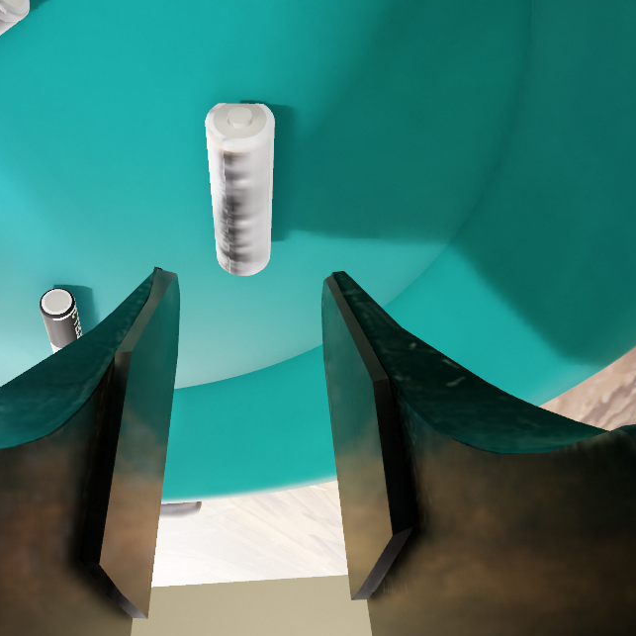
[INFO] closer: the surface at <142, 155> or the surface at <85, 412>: the surface at <85, 412>
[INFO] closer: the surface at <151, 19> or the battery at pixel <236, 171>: the surface at <151, 19>
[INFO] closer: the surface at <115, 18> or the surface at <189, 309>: the surface at <115, 18>
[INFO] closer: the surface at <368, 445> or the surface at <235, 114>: the surface at <368, 445>
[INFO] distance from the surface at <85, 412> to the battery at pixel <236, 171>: 69 mm
